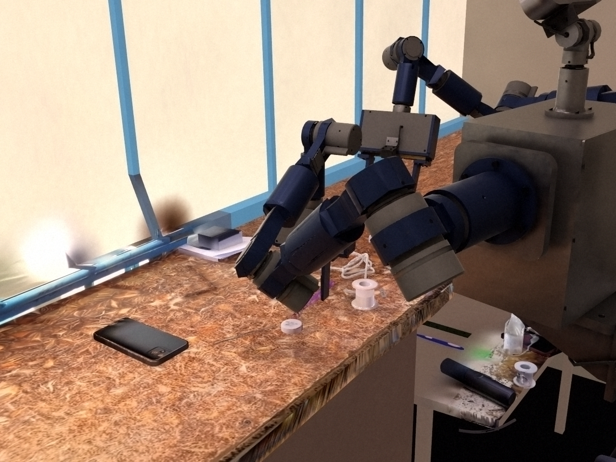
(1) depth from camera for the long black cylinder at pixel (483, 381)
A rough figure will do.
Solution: Around 154 centimetres.
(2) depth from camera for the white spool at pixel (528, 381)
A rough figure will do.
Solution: Around 158 centimetres.
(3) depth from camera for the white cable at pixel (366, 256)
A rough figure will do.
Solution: Around 141 centimetres.
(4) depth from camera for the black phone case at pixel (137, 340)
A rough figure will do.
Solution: Around 116 centimetres.
